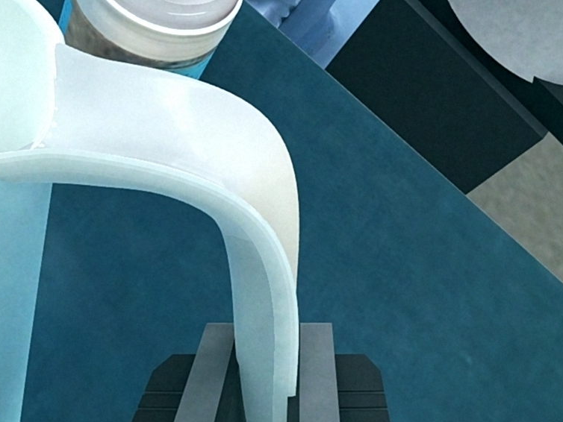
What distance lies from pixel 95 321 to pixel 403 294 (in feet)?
0.503

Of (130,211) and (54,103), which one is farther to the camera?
(130,211)

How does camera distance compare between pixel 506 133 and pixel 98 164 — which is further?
pixel 506 133

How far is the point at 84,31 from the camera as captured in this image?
0.310 m

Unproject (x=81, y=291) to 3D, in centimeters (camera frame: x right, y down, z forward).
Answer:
(-8.2, 3.3, 31.9)

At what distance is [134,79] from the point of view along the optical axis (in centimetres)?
9.8

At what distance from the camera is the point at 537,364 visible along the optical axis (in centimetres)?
40.0

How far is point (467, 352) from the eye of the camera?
385 mm

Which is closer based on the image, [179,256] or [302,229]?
[179,256]

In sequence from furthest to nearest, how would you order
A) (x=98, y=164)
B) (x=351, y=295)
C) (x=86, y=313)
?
(x=351, y=295)
(x=86, y=313)
(x=98, y=164)

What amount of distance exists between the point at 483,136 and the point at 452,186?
0.321ft

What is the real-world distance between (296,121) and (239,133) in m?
0.305

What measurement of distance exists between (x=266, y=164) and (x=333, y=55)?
2.805 ft

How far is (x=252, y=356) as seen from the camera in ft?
0.334

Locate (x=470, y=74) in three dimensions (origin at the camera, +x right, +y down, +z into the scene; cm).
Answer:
(12.3, -8.9, 48.8)

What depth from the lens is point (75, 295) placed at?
1.040 ft

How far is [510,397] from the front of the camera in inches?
15.13

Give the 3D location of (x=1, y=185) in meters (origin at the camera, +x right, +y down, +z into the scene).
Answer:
(-0.029, -0.003, 0.081)

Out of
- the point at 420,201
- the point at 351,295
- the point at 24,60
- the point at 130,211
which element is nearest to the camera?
the point at 24,60

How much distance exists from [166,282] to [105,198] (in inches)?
1.81

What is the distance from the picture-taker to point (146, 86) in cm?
9.8

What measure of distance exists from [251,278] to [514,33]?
1.341 ft

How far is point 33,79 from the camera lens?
107mm
